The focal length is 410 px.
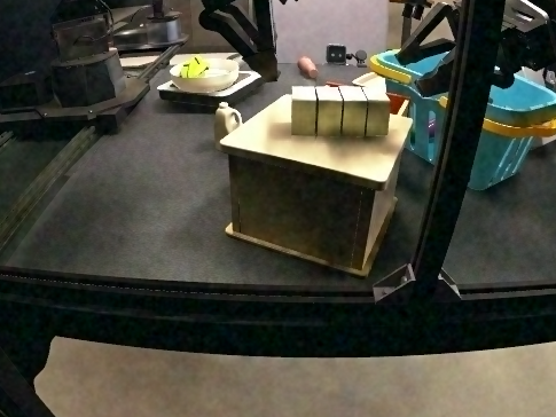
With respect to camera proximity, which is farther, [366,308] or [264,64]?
[366,308]

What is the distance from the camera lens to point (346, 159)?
0.334m

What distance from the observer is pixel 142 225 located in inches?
17.14

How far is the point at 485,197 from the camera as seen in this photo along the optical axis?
482 millimetres

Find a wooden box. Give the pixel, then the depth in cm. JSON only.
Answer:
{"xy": [319, 188], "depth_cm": 34.2}

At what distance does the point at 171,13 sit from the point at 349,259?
0.998 m

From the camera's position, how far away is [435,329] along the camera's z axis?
0.331 metres

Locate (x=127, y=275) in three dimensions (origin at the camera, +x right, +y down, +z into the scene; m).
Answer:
(-0.143, 0.064, 0.371)

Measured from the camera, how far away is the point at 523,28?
0.257 meters

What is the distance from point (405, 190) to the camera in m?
0.493

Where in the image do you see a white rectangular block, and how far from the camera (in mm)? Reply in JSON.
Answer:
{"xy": [352, 103], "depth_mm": 347}

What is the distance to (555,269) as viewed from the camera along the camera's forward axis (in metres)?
0.371

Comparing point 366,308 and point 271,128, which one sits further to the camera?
point 271,128

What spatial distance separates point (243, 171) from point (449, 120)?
0.619 feet

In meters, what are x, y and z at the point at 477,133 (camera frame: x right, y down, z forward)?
(0.124, -0.046, 0.234)

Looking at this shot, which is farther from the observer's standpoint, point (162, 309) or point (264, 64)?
point (162, 309)

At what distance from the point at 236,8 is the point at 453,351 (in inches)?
16.12

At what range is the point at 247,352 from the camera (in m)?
0.401

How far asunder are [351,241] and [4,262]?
1.192 feet
